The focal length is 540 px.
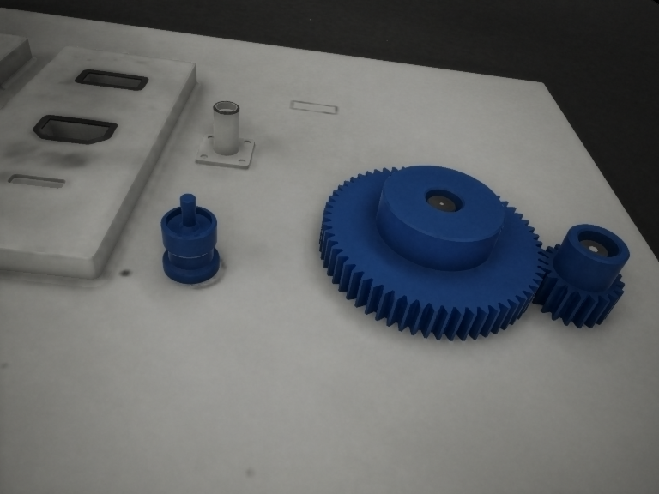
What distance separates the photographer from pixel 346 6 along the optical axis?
340 millimetres

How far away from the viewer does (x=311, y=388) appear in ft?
0.39

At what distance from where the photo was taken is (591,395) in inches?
4.99

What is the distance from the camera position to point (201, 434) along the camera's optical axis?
107 millimetres

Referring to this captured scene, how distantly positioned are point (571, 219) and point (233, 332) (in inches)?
4.72

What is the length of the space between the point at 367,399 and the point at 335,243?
0.04 m

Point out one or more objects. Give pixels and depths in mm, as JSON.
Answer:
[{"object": "large blue gear", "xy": [400, 238], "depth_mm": 138}, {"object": "blue stepped cylinder", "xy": [180, 256], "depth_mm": 132}, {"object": "small blue gear", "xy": [577, 281], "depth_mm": 138}]

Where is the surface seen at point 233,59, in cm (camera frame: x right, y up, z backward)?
(-4.3, 8.4, -24.3)

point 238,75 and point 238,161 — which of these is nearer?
point 238,161

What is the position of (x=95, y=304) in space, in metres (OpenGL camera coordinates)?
(-0.055, -0.014, -0.128)

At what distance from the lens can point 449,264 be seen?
0.14 meters

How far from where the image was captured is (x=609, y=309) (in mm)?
141

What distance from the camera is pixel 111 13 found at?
281 mm

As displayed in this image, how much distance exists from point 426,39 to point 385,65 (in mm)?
68

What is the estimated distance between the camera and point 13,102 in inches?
6.87

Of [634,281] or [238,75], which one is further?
[238,75]

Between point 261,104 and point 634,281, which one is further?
point 261,104
